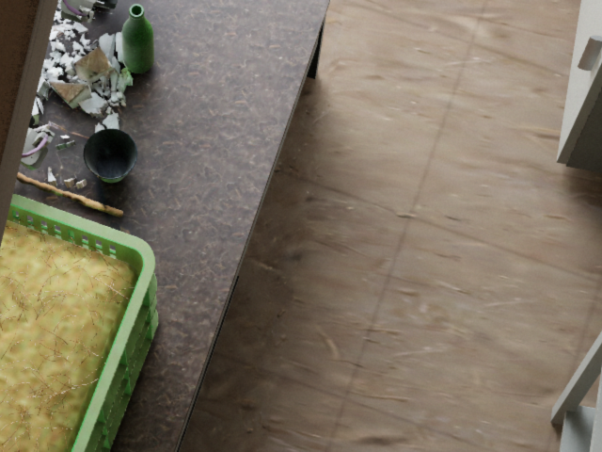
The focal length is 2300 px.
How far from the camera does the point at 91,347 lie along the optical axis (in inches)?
146.65

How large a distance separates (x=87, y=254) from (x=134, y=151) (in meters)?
0.348

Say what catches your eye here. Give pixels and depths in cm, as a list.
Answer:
- dark grey pot (102, 152): 412.3 cm
- brown stick (83, 200): 408.7 cm
- green glass bottle (137, 27): 401.9 cm
- angular fragment (93, 71): 415.7 cm
- wedge-shaped fragment (62, 89): 413.8 cm

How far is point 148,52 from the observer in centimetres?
410.6

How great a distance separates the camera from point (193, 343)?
13.231 feet

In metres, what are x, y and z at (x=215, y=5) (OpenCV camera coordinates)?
(-0.157, -0.407, 4.239)

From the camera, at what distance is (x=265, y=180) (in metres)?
4.136

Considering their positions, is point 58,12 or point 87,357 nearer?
point 87,357

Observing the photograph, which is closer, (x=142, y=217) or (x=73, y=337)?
(x=73, y=337)

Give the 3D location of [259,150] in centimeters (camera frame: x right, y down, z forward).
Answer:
(-7.6, -13.7, 415.3)

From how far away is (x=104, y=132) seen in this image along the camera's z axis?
13.377 ft

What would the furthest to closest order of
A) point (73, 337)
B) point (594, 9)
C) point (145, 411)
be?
1. point (594, 9)
2. point (145, 411)
3. point (73, 337)

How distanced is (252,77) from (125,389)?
0.638 metres

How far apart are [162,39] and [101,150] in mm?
251

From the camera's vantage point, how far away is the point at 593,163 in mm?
4569

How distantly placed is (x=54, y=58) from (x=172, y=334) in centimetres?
56.2

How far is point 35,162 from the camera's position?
3.774m

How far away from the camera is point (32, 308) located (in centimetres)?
372.3
